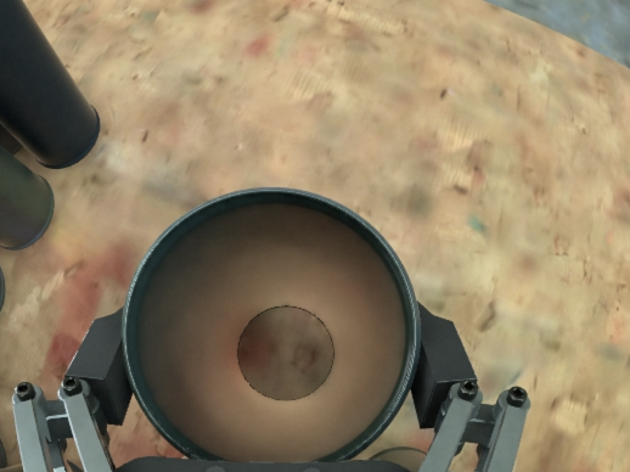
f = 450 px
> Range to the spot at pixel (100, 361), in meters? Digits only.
0.113
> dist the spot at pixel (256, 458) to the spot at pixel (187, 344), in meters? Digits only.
0.079
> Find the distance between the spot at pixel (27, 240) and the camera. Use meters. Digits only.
0.393
